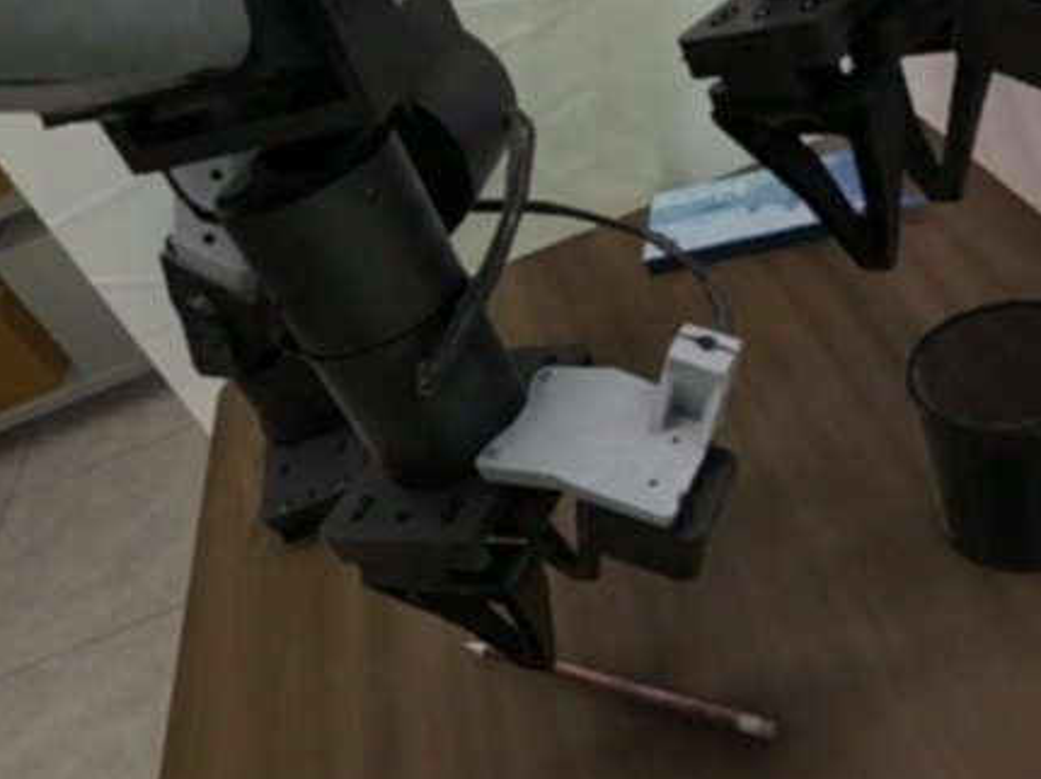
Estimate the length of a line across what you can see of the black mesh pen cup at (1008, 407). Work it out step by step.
True size ≈ 12.5 cm
Opposite edges: (991, 568), (1020, 297)
Size in the image = √((1020 − 991)² + (568 − 297)²) = 273 px
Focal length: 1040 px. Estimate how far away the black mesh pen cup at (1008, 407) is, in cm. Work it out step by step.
Distance = focal length × true size / size in the image = 1040 × 12.5 / 273 = 47.6 cm
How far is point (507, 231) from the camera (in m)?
0.330
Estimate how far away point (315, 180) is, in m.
0.282
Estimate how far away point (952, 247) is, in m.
0.683
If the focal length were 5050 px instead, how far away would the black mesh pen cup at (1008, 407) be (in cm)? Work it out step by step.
Distance = focal length × true size / size in the image = 5050 × 12.5 / 273 = 231.2 cm
